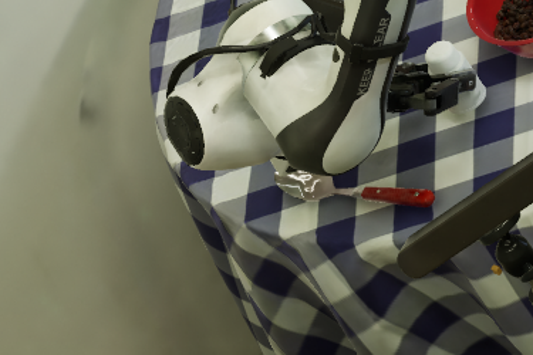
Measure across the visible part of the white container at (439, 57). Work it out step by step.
Physical span ≈ 3.9 cm
Opposite edges: (426, 60), (463, 54)
Span in the image = √((463 - 426)² + (60 - 54)²) = 37 px
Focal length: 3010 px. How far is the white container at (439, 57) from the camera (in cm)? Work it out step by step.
Distance from the camera = focal length × physical span / span in the image = 3010 × 3.9 / 37 = 317.3 cm
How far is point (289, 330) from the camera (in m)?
3.201
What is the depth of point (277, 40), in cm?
272.4
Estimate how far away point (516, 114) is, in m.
2.982
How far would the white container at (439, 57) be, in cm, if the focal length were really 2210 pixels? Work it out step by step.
Distance from the camera = focal length × physical span / span in the image = 2210 × 3.9 / 37 = 232.9 cm
